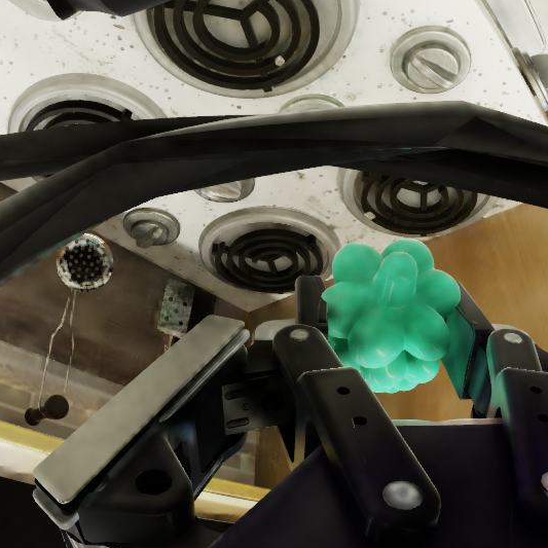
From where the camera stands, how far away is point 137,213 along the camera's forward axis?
1.538 ft

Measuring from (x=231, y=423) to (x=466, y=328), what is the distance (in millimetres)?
67

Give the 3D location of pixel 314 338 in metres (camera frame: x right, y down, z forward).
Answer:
(0.009, 0.015, 0.121)

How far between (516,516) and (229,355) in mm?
66

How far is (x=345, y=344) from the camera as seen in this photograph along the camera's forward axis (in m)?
0.152

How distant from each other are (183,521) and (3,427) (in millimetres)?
188

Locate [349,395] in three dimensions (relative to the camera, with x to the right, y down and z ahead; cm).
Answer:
(1.3, 2.1, 9.4)

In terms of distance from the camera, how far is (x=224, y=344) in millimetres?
112

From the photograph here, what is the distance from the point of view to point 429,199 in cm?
43.3

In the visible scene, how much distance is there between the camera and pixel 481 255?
0.443 meters

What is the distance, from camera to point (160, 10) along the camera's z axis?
28.3 cm

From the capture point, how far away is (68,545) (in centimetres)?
8.0

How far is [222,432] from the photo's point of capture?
0.389 ft

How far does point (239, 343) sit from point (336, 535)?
0.054 m

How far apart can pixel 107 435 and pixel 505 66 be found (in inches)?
13.37

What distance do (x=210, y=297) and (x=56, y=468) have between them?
20.30 inches

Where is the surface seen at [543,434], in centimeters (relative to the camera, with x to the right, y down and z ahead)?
(4.6, 2.7, 8.2)

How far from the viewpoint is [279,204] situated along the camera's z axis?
0.459 m
